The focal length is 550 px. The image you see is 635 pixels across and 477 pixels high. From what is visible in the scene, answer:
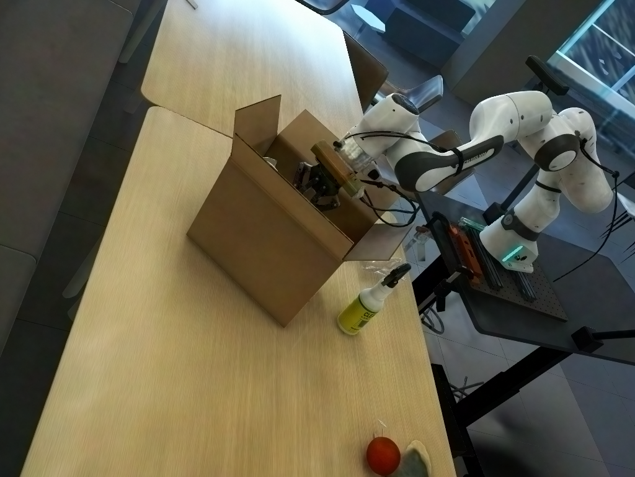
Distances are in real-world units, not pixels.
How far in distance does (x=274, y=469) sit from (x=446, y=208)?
1.173 m

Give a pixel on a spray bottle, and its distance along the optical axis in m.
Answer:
(357, 319), 1.364 m

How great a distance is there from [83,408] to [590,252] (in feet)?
7.256

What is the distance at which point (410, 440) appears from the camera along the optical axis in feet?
4.191

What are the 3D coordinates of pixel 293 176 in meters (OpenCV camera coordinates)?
(-0.062, -0.155, 1.369)

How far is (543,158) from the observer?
4.282 ft

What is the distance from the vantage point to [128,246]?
121.2 cm

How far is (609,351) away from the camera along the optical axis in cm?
185.8

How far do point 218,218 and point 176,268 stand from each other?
0.149m

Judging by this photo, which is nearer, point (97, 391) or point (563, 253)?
point (97, 391)

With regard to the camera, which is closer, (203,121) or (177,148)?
(177,148)

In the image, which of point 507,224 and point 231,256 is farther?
point 507,224

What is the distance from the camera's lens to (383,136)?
1138 millimetres

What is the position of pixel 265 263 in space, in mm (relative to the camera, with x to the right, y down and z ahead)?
(-118, 56, 1245)

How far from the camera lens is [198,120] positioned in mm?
1689

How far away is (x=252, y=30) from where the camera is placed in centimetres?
235.7

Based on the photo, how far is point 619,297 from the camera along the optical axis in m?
2.243

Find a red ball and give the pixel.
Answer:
[390, 458]

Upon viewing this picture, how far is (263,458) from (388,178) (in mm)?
1865
